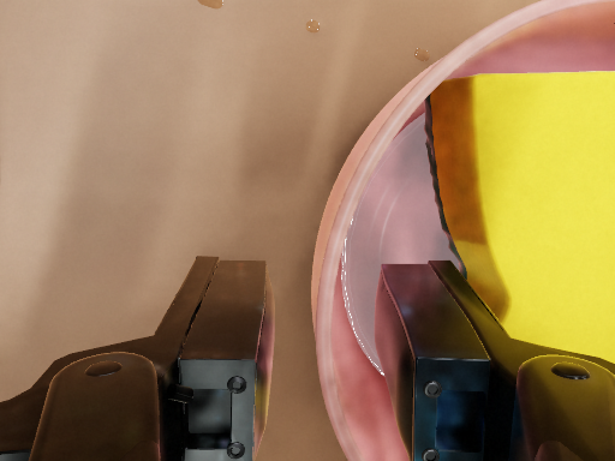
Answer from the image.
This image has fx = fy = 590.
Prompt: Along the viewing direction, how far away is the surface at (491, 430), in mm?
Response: 84 millimeters.

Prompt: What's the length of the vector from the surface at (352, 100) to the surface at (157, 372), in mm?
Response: 110 millimeters.

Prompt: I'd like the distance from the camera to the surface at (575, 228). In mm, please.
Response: 125 millimeters.

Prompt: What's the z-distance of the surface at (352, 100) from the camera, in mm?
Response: 167 millimeters.

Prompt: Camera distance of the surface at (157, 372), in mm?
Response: 79 millimeters.

